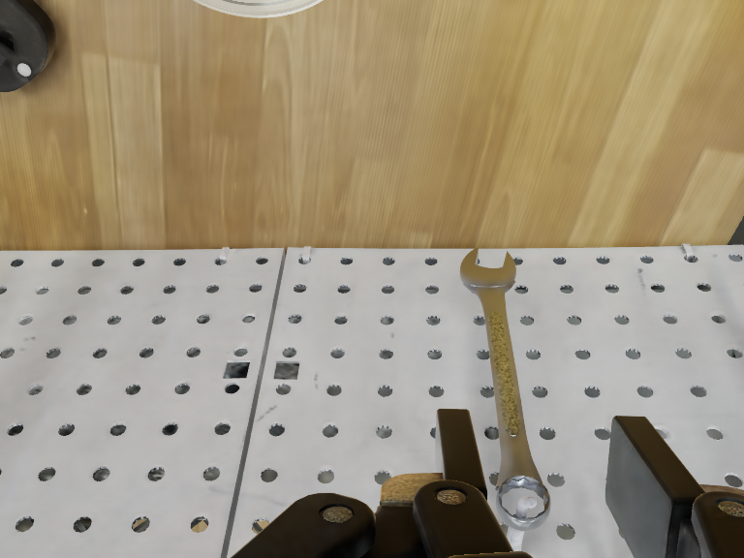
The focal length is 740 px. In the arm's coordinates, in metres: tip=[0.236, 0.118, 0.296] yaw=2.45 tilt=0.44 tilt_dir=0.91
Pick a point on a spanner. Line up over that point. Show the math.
Spanner: pixel (482, 287)
Going straight down, the gripper lands at: (464, 30)
Error right in the image ≈ 0.011 m
Error up in the image ≈ -0.100 m
Image right, in the arm's axes = (cos(yaw), sin(yaw)) = (cos(2.45), sin(2.45)) = (-0.770, 0.638)
Image up, in the arm's axes = (-sin(yaw), cos(yaw)) = (-0.638, -0.770)
Move = error right * image right + error up * image up = 0.011 * (-0.770, 0.638) + (-0.100) * (-0.638, -0.770) = (0.055, 0.084) m
New position = tip + move = (0.236, 0.118) + (0.055, 0.084) = (0.291, 0.202) m
Distance to move = sqrt(0.055^2 + 0.084^2) = 0.100 m
Already lined up (within 0.02 m)? 0.100 >= 0.02, so no
